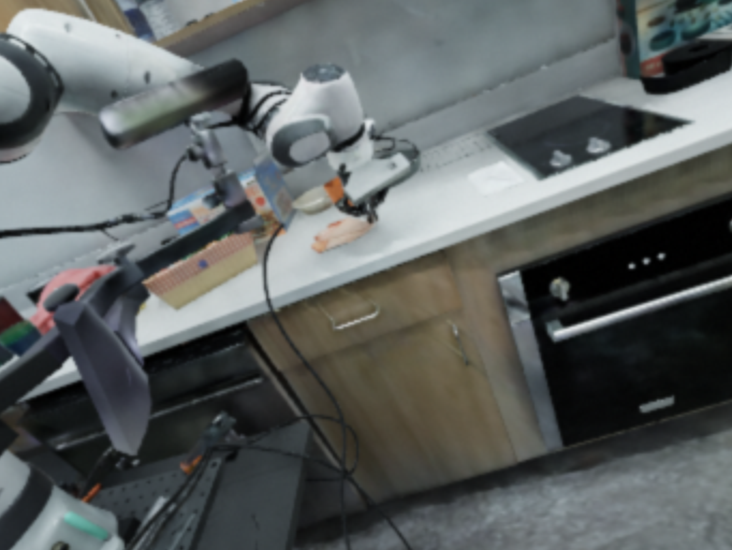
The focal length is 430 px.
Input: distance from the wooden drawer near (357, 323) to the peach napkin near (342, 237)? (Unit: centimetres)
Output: 22.0
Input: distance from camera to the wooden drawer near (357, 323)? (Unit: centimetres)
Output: 89.9
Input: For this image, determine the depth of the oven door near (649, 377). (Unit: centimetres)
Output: 100.4
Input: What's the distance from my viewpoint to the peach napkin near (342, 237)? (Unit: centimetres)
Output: 100.4
